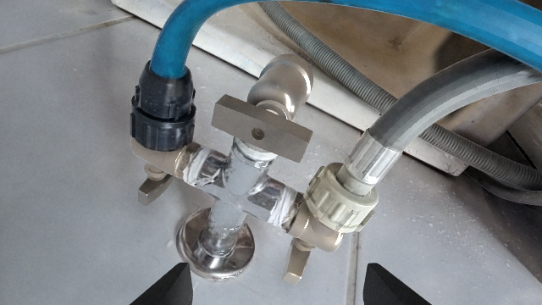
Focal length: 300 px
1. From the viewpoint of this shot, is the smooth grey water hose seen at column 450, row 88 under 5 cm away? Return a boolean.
false
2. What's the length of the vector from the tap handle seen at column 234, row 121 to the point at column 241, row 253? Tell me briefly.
approx 12.2 cm
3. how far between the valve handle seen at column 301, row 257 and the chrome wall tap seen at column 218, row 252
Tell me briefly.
Straight line: 5.6 cm.
